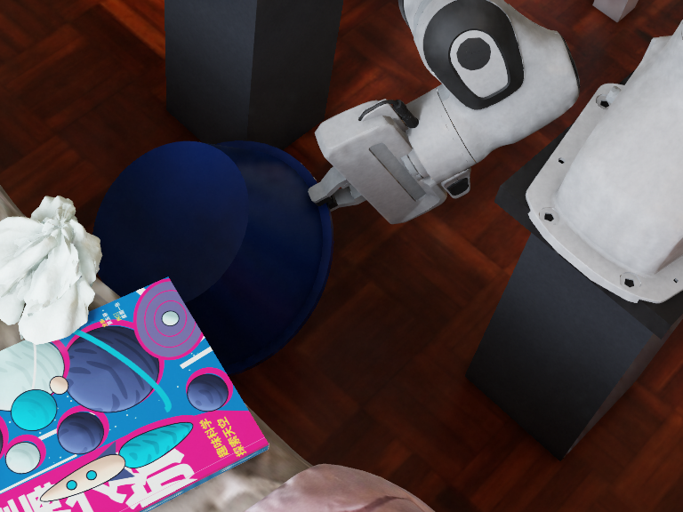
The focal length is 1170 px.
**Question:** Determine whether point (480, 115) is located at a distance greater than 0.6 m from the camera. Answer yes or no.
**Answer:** yes

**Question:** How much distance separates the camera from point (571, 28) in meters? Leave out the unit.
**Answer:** 1.62

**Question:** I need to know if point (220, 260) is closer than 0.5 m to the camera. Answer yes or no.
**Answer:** no

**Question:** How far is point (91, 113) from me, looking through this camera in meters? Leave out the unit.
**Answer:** 1.45

